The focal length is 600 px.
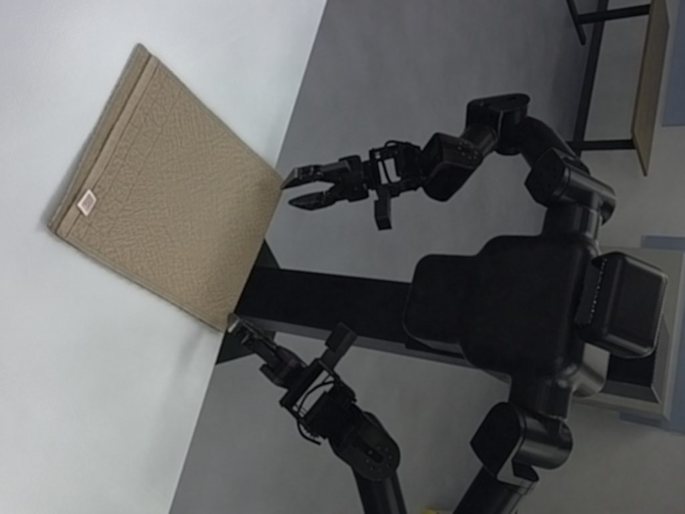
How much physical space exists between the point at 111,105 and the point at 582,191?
80.7cm

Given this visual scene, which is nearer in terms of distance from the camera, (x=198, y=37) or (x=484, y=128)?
(x=198, y=37)

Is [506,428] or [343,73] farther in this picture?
[343,73]

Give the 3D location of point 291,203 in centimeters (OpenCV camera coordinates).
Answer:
(-10.6, -11.0, 124.6)

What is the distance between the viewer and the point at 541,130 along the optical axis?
1.262 meters

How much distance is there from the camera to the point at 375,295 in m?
1.462

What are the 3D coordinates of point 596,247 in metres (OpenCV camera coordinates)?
(0.443, -0.017, 1.051)

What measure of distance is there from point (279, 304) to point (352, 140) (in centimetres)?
139.6

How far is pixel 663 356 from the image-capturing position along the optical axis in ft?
3.942

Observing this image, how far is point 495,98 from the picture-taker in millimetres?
1331

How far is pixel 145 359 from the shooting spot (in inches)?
39.58

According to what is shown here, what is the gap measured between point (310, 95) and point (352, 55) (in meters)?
0.380

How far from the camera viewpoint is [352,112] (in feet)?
9.152

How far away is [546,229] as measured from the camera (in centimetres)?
109.6

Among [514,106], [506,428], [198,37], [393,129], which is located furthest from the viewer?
[393,129]

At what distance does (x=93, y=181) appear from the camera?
89.3cm

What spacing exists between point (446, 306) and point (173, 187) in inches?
21.47
